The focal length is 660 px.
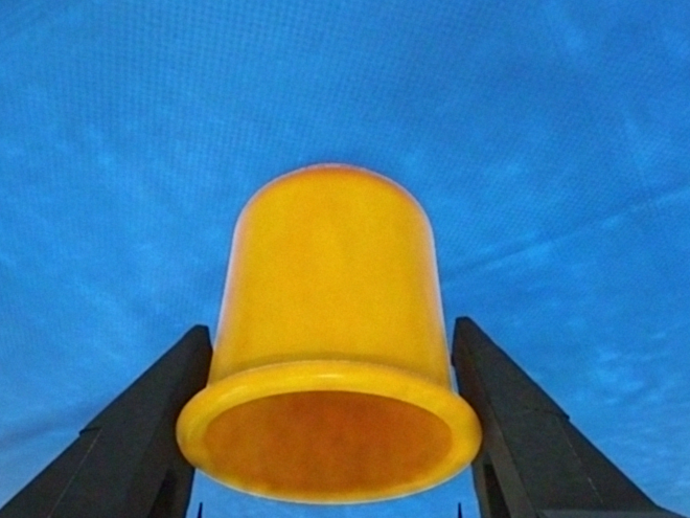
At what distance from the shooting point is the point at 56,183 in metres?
0.221

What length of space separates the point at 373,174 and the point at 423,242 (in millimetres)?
19

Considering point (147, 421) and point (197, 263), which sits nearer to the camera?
point (147, 421)

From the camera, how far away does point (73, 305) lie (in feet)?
0.898

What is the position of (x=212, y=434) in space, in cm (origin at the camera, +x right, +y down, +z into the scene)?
(-2.7, 3.6, 13.8)

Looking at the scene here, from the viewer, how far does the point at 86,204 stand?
0.750 feet

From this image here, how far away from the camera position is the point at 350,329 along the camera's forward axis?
0.121m

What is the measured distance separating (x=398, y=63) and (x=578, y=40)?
1.96 inches

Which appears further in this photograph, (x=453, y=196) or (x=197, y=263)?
(x=197, y=263)

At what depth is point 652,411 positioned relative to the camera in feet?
1.183

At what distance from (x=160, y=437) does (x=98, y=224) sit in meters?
0.135

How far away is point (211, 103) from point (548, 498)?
0.473 feet

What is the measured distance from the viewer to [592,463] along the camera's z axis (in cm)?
10.9

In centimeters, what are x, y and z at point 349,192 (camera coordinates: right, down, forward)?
(0.1, -1.5, 14.4)

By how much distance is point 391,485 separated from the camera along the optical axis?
0.149 meters

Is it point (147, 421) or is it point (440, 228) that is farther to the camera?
point (440, 228)

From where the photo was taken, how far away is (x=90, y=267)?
0.255 metres
